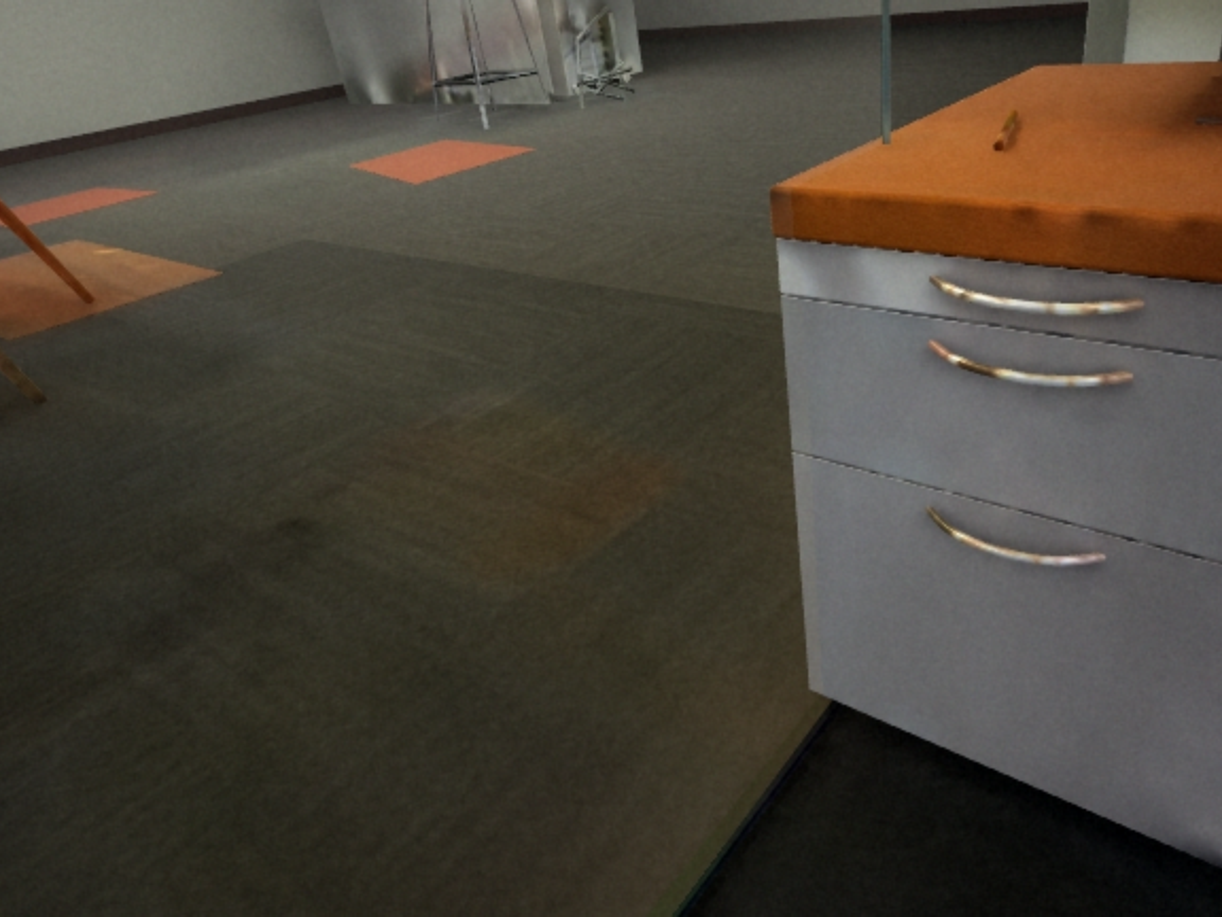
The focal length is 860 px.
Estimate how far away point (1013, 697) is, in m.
0.742
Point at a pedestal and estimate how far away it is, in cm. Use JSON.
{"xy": [1106, 542], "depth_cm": 61.9}
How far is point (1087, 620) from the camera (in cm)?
66.0
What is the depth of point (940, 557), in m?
0.717
